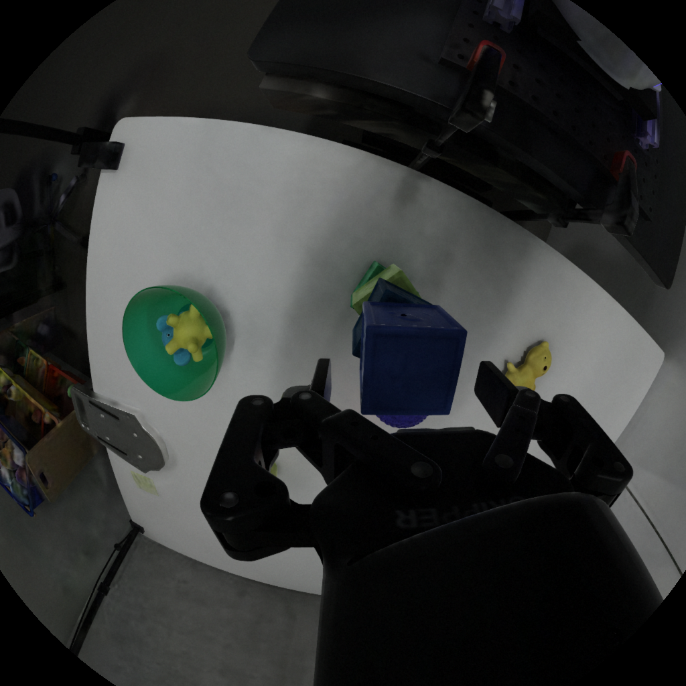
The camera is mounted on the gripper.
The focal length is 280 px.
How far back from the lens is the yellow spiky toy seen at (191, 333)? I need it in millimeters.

301

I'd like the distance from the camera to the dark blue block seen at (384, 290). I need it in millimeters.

190

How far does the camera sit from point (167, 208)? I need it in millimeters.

309

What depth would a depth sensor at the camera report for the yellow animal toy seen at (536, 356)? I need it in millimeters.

343

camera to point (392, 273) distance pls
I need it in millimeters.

250

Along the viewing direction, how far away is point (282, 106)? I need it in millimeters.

234

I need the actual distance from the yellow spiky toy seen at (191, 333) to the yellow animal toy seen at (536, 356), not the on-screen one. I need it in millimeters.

458

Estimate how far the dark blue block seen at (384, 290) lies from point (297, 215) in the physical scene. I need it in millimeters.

191

